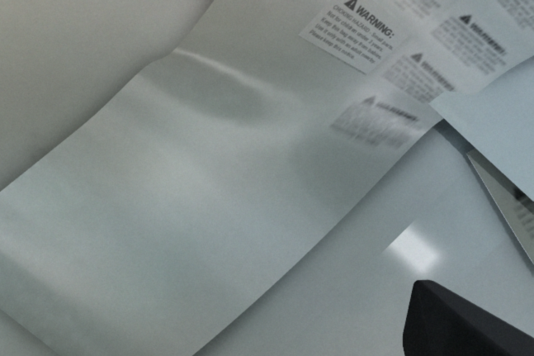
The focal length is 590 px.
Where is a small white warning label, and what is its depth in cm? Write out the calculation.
Pixel: (364, 40)
Endpoints: (323, 7), (383, 58)
Apparent size = sqrt((383 - 323)^2 + (58 - 7)^2) = 79 px
True size: about 2.7 cm
Depth = focal length * true size / apparent size = 590 * 2.7 / 79 = 20.2 cm
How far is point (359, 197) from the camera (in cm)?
21.1
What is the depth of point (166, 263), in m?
0.204
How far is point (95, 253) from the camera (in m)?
0.200
